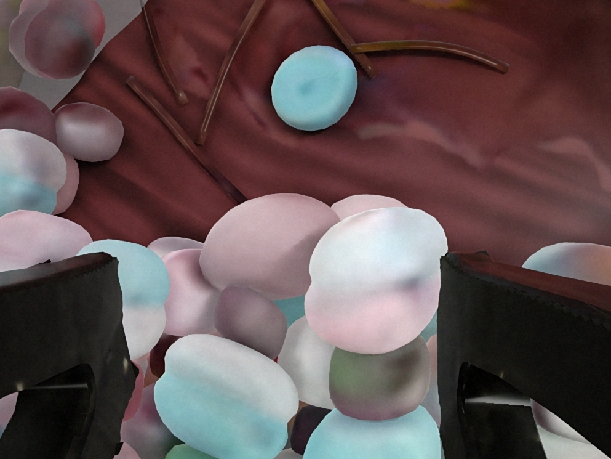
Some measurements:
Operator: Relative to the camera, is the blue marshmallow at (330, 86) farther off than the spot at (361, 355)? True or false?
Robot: True.
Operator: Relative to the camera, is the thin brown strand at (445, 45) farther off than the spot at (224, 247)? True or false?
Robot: True.
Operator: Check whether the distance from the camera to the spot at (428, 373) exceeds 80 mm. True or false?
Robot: True.
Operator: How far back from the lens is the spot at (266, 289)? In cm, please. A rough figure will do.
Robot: Roughly 15 cm.
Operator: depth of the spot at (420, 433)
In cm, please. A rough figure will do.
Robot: Roughly 12 cm.
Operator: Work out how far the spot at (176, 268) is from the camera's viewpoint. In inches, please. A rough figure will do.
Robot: Roughly 6 in.
